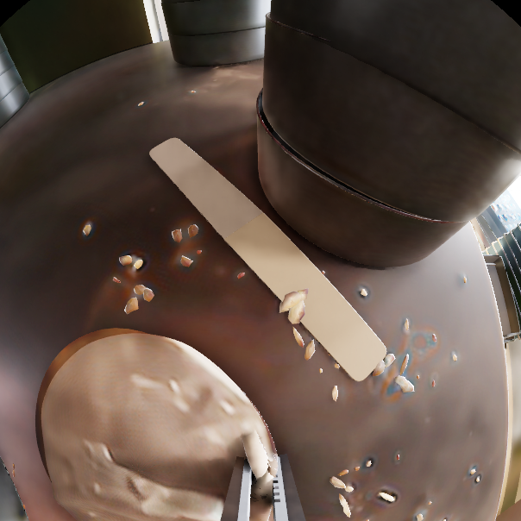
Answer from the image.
lens-to-flat beige stick distance	145 millimeters
Fingers up or down in cam image for the flat beige stick	up
the flat beige stick lateral offset from jaws	3 millimeters to the left
